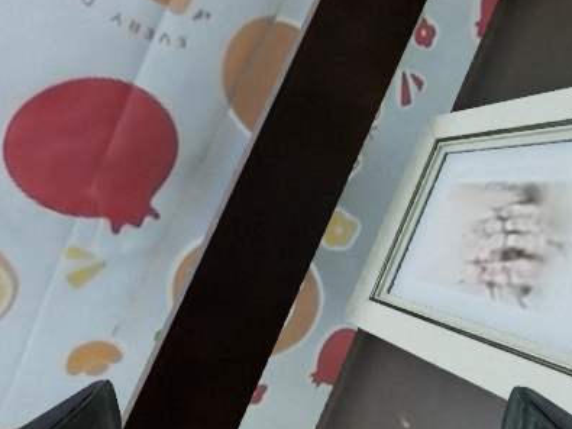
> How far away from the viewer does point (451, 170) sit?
269 millimeters
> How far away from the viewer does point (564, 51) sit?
253 millimeters
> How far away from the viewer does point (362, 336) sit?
287 millimeters
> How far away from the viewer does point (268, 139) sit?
249 millimeters
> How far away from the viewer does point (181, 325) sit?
234 millimeters
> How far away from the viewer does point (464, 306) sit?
215 millimeters
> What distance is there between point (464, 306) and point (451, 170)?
89 millimeters
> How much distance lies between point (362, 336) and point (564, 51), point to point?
200 millimeters
